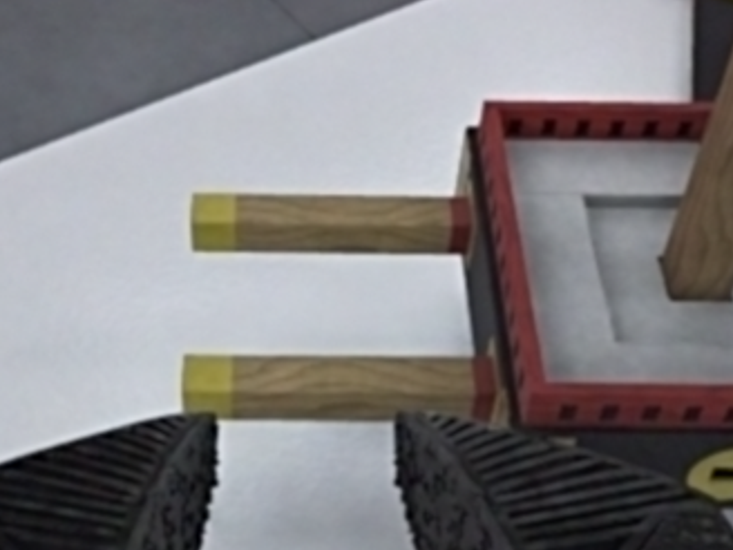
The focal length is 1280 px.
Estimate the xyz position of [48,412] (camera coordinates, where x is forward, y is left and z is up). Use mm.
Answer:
(408, 103, -44)

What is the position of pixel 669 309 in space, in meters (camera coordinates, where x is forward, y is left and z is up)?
(0.351, -0.081, -0.010)

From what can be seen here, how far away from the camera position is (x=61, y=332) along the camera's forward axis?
0.432m

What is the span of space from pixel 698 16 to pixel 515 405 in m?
0.310

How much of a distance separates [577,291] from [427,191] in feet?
0.507

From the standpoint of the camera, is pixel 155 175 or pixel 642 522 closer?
pixel 642 522

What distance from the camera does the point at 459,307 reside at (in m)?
0.453

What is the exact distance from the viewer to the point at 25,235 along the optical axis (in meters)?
0.463

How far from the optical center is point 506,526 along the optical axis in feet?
0.441

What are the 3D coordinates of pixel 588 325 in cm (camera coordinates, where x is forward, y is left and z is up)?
(33.9, -5.8, -1.3)

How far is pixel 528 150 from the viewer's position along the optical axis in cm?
38.5

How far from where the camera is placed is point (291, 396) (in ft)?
1.083

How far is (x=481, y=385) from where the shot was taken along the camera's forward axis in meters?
0.335

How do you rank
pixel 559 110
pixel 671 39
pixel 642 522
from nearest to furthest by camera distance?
pixel 642 522 < pixel 559 110 < pixel 671 39

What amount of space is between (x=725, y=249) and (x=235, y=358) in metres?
0.130

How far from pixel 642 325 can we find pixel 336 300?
0.439ft

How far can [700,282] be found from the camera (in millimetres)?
350

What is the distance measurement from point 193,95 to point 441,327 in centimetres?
15.5

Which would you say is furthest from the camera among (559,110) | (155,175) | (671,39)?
(671,39)

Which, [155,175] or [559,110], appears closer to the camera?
[559,110]

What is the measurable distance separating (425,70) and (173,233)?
0.141 meters

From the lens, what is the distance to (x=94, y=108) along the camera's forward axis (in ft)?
5.799
